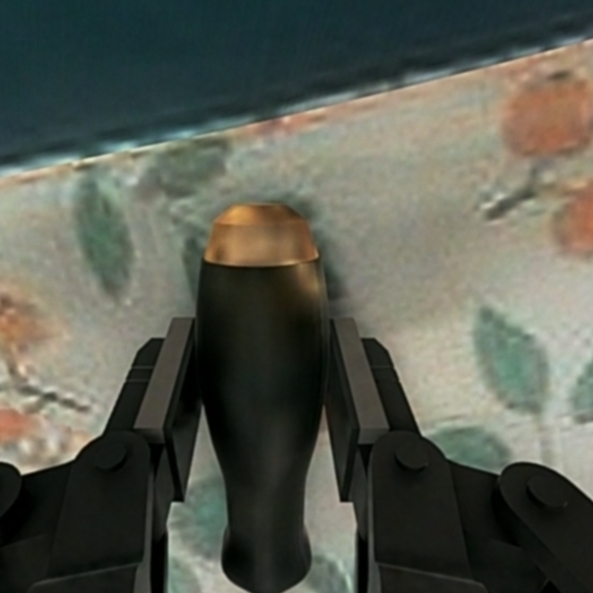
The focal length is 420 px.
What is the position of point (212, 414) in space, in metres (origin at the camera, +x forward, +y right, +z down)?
(0.095, -0.020, 0.027)

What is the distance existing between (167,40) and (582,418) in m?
0.160

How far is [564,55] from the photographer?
0.374ft

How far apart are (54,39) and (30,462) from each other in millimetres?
122

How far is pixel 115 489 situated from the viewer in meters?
0.061

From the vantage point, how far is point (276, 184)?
11.5 centimetres

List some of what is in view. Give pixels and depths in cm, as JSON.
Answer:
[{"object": "black handled screwdriver", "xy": [256, 367], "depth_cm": 8.6}]

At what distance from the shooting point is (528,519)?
0.062 metres

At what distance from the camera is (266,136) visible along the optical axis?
113 millimetres

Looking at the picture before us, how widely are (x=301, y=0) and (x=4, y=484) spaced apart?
0.121 m

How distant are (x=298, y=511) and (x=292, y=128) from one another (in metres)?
0.099

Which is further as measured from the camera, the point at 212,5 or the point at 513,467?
the point at 212,5

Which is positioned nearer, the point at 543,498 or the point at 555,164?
the point at 543,498

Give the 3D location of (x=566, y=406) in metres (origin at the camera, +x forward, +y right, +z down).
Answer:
(0.134, 0.081, 0.033)

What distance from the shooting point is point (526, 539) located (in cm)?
6.2

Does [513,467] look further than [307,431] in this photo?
No

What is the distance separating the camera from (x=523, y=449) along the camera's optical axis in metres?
0.136

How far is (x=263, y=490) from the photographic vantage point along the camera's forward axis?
0.326ft
